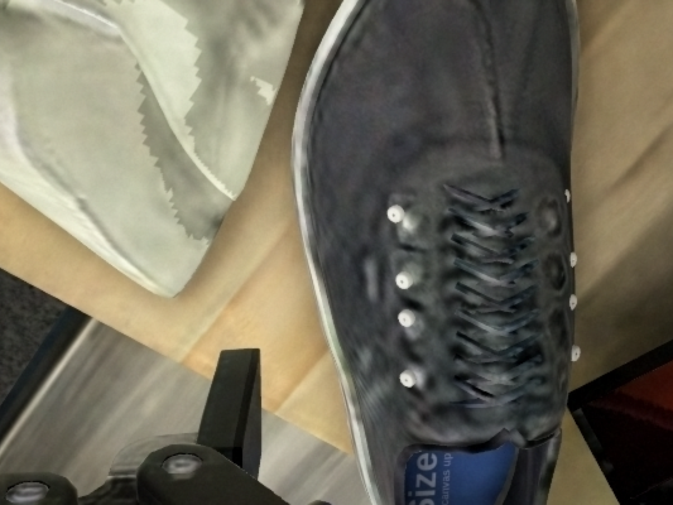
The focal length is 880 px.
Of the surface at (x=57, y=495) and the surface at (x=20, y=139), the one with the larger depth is the surface at (x=20, y=139).
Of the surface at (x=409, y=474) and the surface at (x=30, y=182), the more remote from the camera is the surface at (x=409, y=474).
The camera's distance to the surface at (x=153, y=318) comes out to 313mm.
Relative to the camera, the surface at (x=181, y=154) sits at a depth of 253mm.
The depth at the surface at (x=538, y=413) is 247mm.
